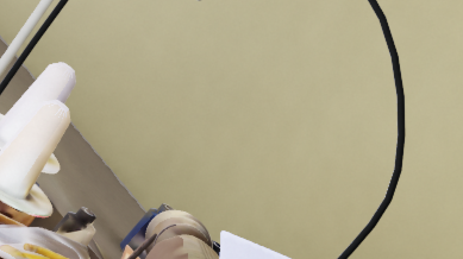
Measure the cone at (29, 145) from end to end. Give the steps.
True size ≈ 11.9 cm
Edge pixels: (0, 190), (60, 101)
Size in the image = √((60 - 0)² + (190 - 101)²) = 107 px
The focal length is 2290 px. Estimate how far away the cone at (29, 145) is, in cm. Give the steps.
Distance = focal length · true size / size in the image = 2290 · 11.9 / 107 = 254.7 cm
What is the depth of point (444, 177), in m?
3.669
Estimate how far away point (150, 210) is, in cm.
322.9
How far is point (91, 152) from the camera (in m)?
3.471
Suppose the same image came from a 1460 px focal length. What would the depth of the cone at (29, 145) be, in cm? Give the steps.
Distance = focal length · true size / size in the image = 1460 · 11.9 / 107 = 162.4 cm
